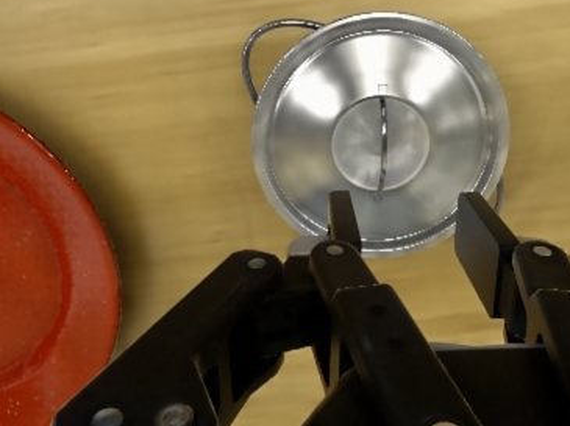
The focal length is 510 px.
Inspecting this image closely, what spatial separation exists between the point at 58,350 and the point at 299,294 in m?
0.282

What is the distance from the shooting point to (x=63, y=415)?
3.23 inches

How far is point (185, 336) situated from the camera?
0.098 m

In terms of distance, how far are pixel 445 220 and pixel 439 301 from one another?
10.2 centimetres

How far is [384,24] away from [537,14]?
0.108 metres

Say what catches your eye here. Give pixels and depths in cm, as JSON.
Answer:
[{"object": "silver pot", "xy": [314, 25], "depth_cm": 23.1}]

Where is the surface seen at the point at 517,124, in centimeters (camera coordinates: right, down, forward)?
(13.6, -5.3, 29.0)

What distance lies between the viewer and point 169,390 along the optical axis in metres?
0.086

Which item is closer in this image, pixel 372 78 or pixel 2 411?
pixel 372 78

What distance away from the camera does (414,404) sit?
0.077m

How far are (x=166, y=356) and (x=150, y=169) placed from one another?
23.5 centimetres

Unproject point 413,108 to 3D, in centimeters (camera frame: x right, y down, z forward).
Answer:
(5.8, -4.8, 22.7)

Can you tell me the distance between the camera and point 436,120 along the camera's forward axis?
230 mm

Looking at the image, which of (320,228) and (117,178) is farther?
(117,178)

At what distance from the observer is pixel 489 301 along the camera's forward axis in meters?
0.141

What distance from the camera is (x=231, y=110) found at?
0.296m

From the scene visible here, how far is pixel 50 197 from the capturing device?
30.3 centimetres
